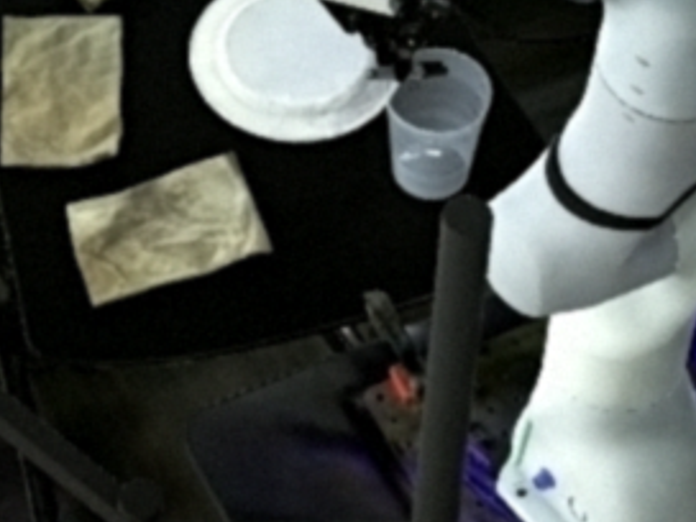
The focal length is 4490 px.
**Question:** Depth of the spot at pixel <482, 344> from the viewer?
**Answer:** Approx. 3.73 meters.

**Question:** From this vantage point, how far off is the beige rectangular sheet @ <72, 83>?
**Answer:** Approx. 3.97 meters.

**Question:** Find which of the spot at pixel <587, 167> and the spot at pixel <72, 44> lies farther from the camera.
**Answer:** The spot at pixel <72, 44>.

